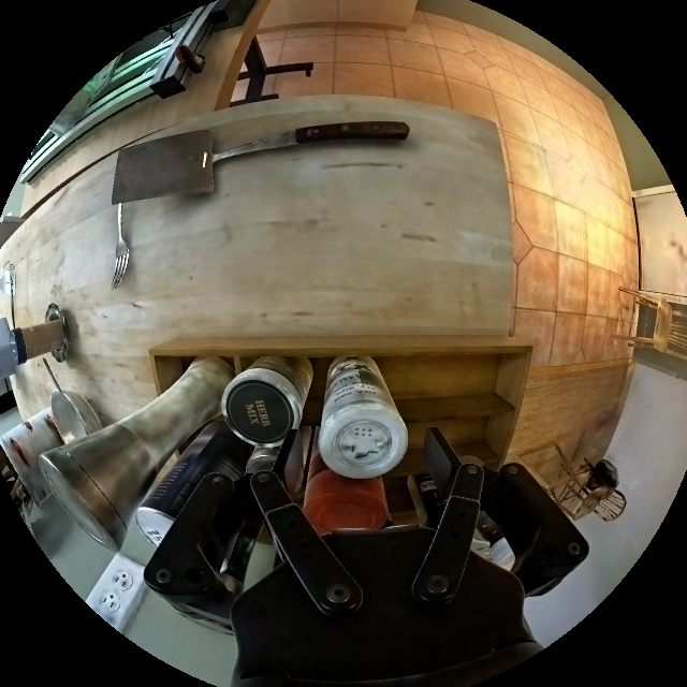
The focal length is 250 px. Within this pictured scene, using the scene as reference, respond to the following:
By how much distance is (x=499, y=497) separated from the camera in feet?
0.263

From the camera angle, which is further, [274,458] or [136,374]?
[136,374]

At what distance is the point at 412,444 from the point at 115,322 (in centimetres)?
39.3

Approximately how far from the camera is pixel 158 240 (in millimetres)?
209

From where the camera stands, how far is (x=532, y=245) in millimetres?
1056

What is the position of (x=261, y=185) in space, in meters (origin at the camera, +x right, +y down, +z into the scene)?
(-0.079, -0.153, 0.202)

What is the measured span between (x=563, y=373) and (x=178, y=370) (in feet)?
6.304

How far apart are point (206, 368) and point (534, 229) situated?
63.24 inches

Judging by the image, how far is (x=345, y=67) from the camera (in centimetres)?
81.2

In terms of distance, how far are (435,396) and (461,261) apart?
0.139 metres

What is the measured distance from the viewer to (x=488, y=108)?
0.860 m

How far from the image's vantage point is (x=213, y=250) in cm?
21.5

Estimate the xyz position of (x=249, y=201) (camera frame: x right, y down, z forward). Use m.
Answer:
(-0.091, -0.137, 0.205)

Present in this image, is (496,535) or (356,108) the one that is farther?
(356,108)

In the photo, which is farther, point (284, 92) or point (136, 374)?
point (284, 92)

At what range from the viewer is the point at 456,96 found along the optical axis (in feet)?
2.793

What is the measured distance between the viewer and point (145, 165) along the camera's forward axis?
0.508 ft

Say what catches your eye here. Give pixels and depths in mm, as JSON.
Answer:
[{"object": "metal turner", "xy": [175, 166], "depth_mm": 171}, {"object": "tall grinder", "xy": [178, 418], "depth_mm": 149}, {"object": "white shaker", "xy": [344, 371], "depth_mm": 182}]
